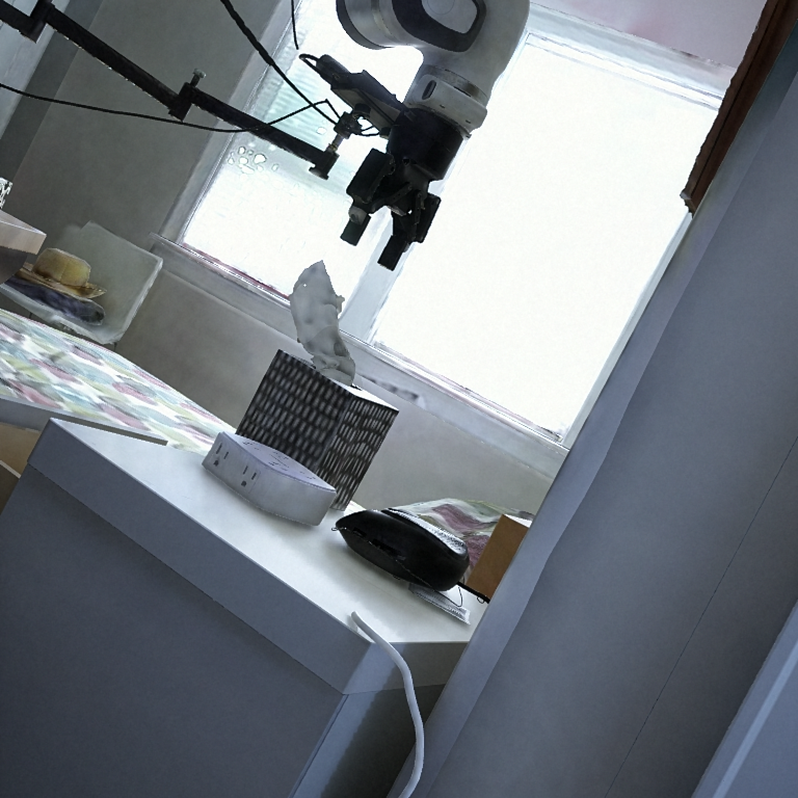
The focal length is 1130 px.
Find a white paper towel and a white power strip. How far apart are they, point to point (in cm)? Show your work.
White paper towel: pixel (319, 298), depth ~ 130.5 cm
White power strip: pixel (243, 464), depth ~ 106.6 cm
Difference in the image plane ~ 18.6 cm
Depth difference = 130.5 - 106.6 = 23.9 cm
Total distance = sqrt(difference in the image plane**2 + depth difference**2) = sqrt(18.6**2 + 23.9**2) = 30.3 cm
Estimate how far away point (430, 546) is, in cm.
107.3
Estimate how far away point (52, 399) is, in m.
2.43
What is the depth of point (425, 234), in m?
1.34
